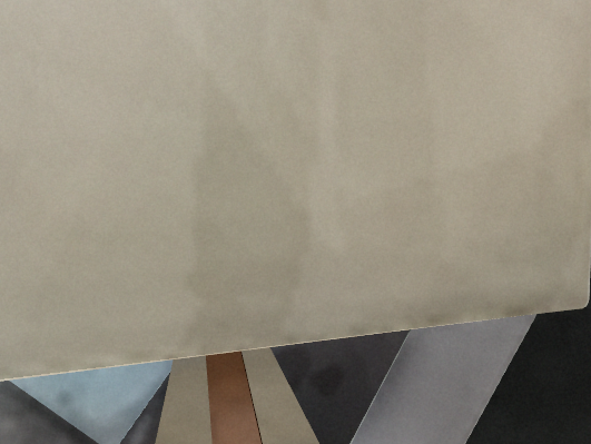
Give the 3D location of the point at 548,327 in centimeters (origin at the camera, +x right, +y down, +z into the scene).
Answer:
(23.1, 10.0, 70.5)

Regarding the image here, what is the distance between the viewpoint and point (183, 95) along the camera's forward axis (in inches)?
2.76

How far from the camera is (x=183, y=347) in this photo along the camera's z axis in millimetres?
72

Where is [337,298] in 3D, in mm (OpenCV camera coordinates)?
(4, 9, 81)

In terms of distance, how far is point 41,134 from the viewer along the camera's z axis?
0.209 ft

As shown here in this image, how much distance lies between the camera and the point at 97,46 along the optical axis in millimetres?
66

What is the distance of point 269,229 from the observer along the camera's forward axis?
2.99 inches

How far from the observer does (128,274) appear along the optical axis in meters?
0.069

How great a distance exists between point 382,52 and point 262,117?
0.054 feet

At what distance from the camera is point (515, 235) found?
0.092m

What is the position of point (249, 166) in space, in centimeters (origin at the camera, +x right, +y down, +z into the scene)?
(-0.5, -0.6, 7.4)

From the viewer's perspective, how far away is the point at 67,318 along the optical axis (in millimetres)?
66

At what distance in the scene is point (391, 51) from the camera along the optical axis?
0.267 feet

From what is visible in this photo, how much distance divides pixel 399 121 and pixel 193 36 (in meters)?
0.026
